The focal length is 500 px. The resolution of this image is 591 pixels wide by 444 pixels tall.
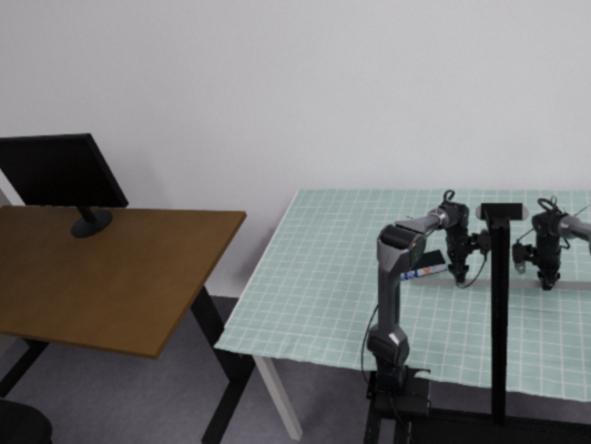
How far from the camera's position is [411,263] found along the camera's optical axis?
1124 millimetres

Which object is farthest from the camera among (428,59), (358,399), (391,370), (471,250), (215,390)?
(215,390)

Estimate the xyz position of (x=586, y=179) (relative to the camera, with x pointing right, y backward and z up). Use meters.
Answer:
(0.994, -1.694, 0.146)

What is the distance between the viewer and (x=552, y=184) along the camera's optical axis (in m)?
1.748

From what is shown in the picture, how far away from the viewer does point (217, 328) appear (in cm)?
211.2

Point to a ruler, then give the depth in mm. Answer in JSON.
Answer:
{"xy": [581, 285], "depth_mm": 1367}

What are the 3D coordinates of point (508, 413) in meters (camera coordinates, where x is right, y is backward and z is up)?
(0.832, -1.941, -0.747)

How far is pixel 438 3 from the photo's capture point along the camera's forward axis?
1.492m

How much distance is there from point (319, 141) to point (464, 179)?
563 millimetres

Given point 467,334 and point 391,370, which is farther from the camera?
point 467,334

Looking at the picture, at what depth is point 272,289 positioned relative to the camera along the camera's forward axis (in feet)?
5.608

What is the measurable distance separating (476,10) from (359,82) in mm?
434

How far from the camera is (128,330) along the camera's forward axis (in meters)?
1.753

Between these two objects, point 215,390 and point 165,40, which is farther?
point 215,390

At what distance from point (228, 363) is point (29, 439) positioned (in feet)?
2.585

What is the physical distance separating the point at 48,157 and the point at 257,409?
1.399m

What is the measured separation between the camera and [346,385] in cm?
221.2

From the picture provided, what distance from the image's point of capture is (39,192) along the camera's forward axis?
2.282 metres
